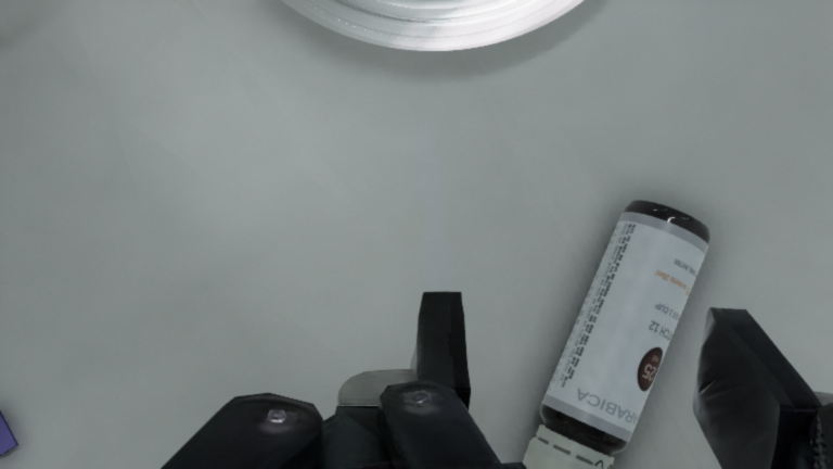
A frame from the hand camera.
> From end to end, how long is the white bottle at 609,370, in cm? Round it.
6 centimetres
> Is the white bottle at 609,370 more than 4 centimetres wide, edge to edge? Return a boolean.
false
